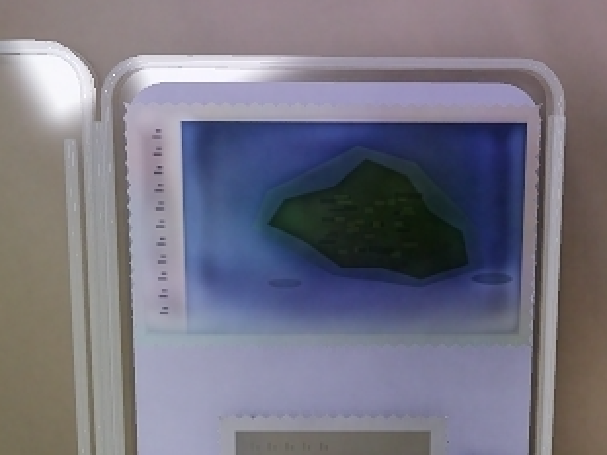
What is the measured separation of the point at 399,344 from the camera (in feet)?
0.382

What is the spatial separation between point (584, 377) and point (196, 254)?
0.055 m

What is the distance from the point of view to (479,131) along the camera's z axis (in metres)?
0.112

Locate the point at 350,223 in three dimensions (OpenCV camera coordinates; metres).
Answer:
(0.006, 0.000, 0.114)

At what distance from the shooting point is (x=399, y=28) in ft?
0.385

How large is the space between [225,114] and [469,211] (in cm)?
3.2

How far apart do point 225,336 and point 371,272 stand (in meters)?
0.020

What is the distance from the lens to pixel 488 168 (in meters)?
0.113

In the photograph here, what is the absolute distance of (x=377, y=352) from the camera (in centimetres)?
11.7

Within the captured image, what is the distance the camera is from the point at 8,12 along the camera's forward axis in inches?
4.70

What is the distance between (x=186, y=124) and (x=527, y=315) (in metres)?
0.049

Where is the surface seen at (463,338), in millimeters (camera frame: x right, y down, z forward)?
(21, 14, 116)

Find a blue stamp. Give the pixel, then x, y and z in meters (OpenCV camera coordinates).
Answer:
[248, 233], at (-0.007, 0.001, 0.114)

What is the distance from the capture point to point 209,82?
0.373ft

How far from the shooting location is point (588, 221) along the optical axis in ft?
0.391
